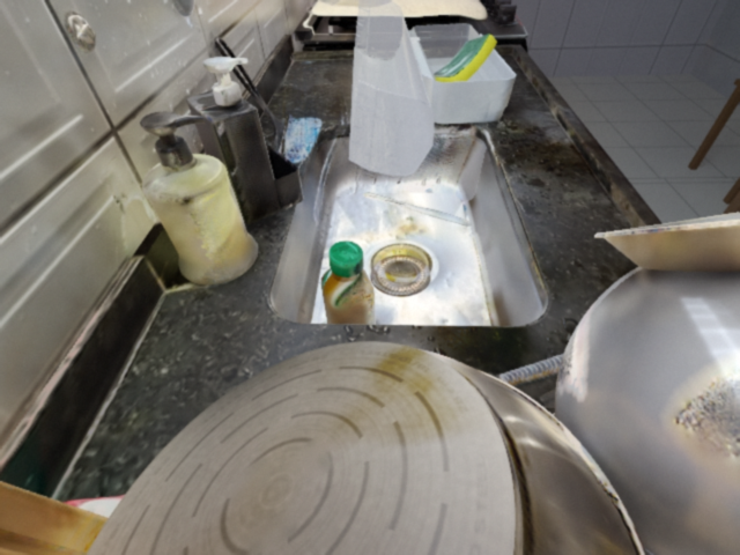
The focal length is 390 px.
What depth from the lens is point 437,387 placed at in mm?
189

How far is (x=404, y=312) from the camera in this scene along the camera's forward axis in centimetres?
54.4

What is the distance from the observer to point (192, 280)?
16.21 inches

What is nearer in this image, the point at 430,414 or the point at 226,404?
the point at 430,414

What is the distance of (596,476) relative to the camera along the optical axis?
0.172 meters

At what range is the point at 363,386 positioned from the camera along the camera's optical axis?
211 mm

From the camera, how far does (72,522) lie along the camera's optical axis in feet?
0.686

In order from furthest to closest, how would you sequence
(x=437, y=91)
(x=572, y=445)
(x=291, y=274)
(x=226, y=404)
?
1. (x=437, y=91)
2. (x=291, y=274)
3. (x=226, y=404)
4. (x=572, y=445)

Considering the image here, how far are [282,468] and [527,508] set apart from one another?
0.107m

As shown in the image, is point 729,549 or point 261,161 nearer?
point 729,549

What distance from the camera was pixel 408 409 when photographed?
184 mm

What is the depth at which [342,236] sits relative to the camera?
2.177ft

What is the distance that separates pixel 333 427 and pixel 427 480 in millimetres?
59

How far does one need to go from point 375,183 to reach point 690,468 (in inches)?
26.36

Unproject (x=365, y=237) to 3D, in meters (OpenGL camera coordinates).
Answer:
(-0.007, 0.068, -0.660)

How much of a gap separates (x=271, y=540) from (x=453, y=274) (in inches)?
19.04

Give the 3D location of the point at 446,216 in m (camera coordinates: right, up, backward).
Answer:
(0.137, 0.108, -0.689)
